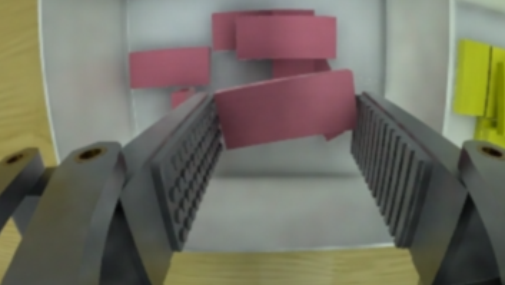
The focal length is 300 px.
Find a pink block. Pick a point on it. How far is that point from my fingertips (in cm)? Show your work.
Where the fingertips would meet: pixel (287, 122), depth ≈ 10.2 cm
Pink block: pixel (256, 112), depth ≈ 9.5 cm
Ahead = object depth - fingertip depth = 9.5 - 10.2 = -0.7 cm
Right of the fingertips ≈ -1.0 cm
Down from the fingertips ≈ -0.2 cm
Total distance = √(ahead² + right² + down²) = √((-0.7)² + (-1.0)² + (-0.2)²) = 1.2 cm
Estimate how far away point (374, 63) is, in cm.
14.9
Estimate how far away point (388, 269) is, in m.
0.208
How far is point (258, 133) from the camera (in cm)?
9.8
